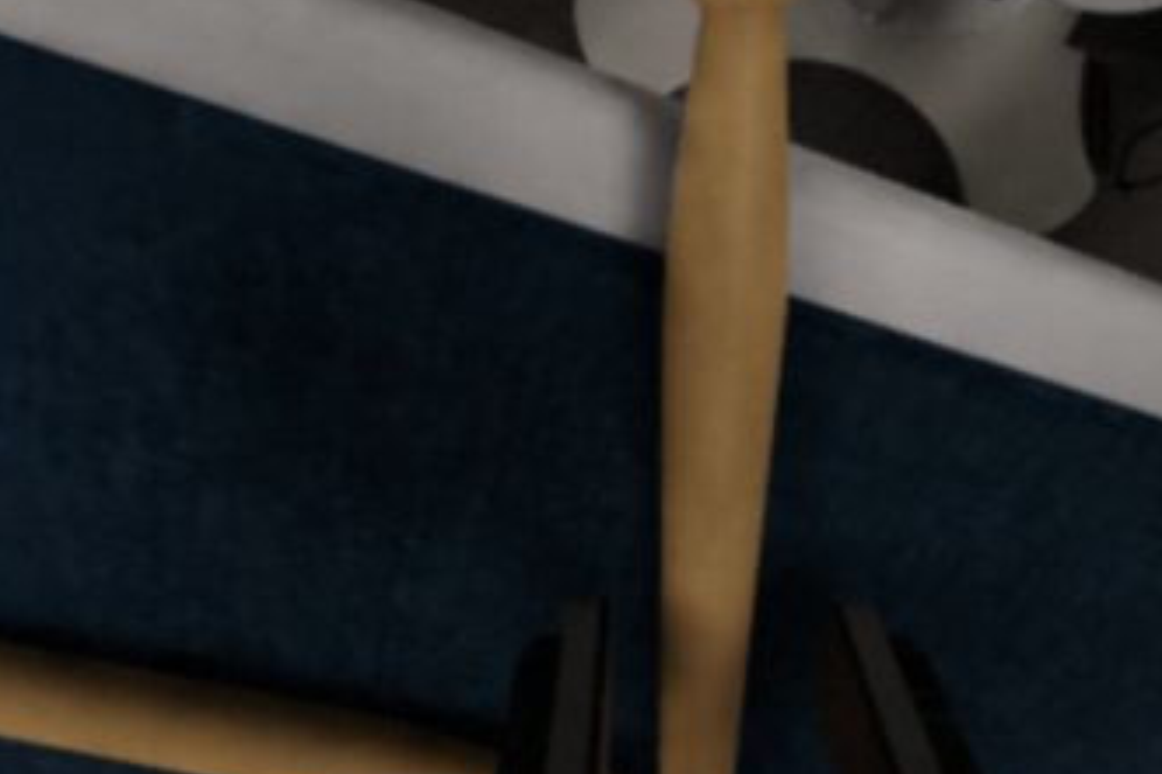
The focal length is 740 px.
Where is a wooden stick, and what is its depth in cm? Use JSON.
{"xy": [715, 250], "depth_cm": 8.9}
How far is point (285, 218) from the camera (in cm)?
10.4
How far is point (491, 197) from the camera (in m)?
0.10
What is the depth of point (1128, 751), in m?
0.16
